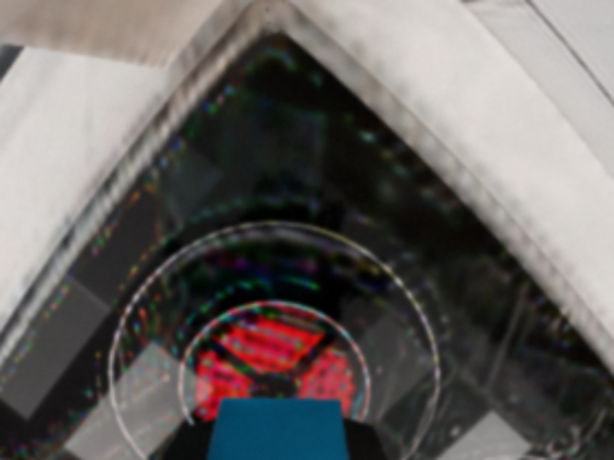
point (359, 454) depth (cm):
11.4
depth reading for point (269, 430) (cm):
12.1
point (284, 450) z-depth (cm):
11.3
point (273, 456) depth (from camera) (cm):
11.1
